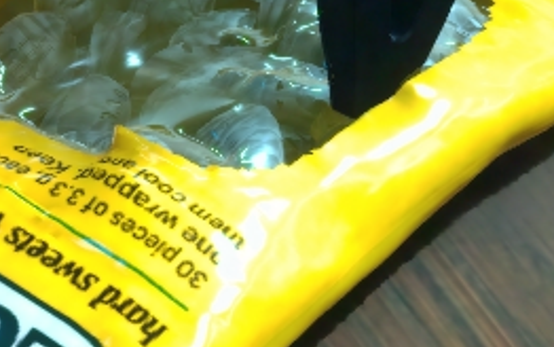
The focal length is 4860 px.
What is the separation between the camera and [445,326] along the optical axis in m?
0.76

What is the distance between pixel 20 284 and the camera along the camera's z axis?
0.73m

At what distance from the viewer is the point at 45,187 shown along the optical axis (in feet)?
2.44

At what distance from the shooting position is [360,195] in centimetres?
75.2

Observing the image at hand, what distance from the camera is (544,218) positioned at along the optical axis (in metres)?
0.78

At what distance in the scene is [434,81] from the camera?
0.77 metres

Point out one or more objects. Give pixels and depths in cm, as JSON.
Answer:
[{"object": "yellow candy bag", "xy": [151, 242], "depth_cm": 73.4}]

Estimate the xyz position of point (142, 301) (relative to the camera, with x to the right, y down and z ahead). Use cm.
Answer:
(-2.0, 1.9, 72.9)

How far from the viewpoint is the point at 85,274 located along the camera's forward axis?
2.406ft

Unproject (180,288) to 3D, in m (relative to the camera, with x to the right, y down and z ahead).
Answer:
(-0.014, 0.017, 0.731)

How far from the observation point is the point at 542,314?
75.7 centimetres
